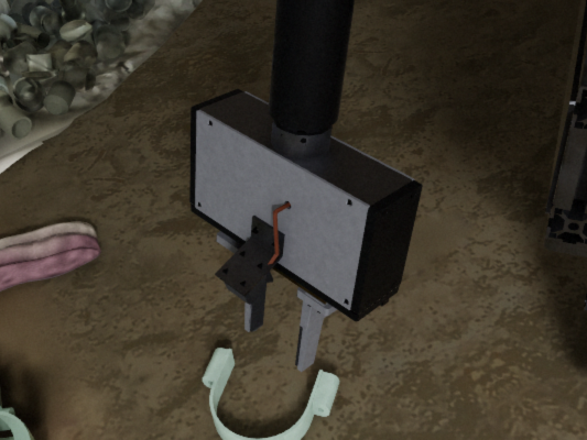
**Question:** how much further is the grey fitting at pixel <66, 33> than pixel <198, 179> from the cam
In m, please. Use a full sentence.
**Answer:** With pixel <198, 179> set to zero depth, the grey fitting at pixel <66, 33> sits at 0.603 m.

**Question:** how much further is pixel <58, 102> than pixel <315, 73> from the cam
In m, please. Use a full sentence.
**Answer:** With pixel <315, 73> set to zero depth, pixel <58, 102> sits at 0.618 m.

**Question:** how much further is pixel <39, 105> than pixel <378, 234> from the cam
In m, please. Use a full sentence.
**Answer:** With pixel <378, 234> set to zero depth, pixel <39, 105> sits at 0.635 m.

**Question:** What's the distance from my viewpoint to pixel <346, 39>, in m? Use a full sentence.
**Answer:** Pixel <346, 39> has a depth from the camera of 0.426 m.

